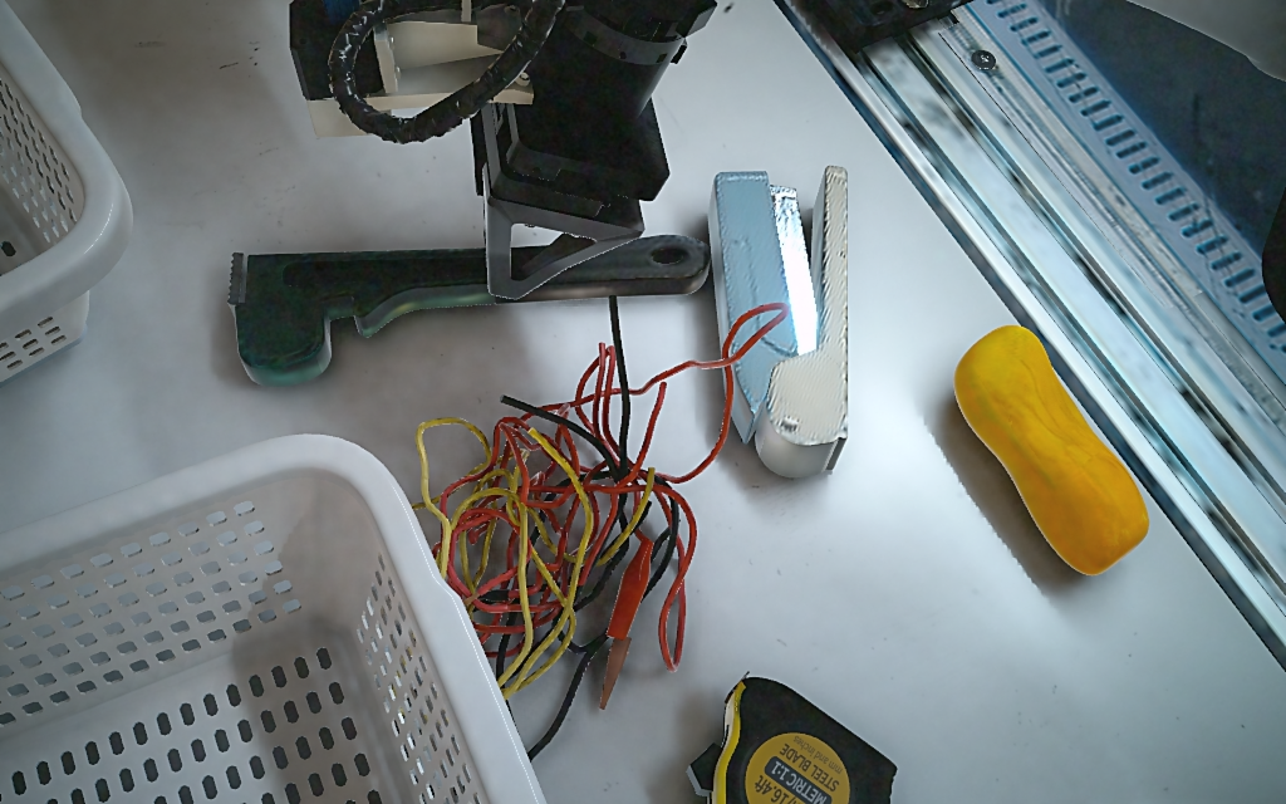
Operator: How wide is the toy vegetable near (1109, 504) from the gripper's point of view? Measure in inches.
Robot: 1.6 in
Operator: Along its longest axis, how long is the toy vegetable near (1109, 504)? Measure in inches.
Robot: 4.4 in
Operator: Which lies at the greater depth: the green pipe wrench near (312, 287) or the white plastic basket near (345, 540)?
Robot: The green pipe wrench
